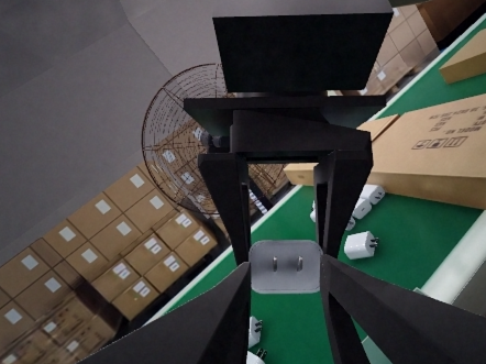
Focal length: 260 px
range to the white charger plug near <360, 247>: 17.7 inches.
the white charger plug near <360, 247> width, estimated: 2.2 inches.
